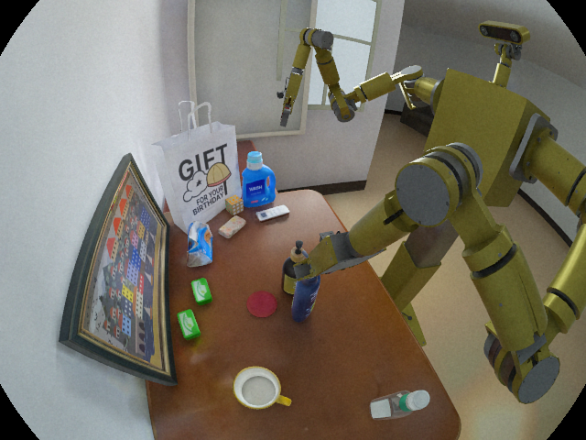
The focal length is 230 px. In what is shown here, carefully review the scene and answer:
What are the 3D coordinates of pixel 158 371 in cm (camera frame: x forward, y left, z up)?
(39.4, 31.2, -35.3)

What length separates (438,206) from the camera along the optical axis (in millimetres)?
172

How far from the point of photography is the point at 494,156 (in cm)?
38.0

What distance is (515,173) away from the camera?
1.094 ft

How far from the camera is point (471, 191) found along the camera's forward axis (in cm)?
17.3

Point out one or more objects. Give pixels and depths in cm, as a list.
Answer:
- framed poster [111,258]: 40.4 cm
- small patterned cube [237,203]: 91.9 cm
- blue tissue pack [203,248]: 71.8 cm
- white paper gift bag [202,166]: 77.2 cm
- clear plastic bottle [392,410]: 33.1 cm
- white remote control [272,214]: 94.0 cm

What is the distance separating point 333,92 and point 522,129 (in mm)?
686

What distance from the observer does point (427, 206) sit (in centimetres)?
18.2

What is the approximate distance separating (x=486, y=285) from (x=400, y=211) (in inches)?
4.73

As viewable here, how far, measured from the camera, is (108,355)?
0.261m

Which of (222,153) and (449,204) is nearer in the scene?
(449,204)

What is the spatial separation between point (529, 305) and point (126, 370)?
2.025 ft

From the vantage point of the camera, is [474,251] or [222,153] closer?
[474,251]

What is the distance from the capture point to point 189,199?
0.778 meters

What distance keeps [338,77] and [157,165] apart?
736mm

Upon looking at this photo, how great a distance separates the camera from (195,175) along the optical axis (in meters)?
0.762

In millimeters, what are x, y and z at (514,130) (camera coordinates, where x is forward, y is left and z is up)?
(310, -480, 194)

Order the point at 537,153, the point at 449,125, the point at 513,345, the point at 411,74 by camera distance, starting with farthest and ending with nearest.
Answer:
the point at 411,74 → the point at 449,125 → the point at 537,153 → the point at 513,345
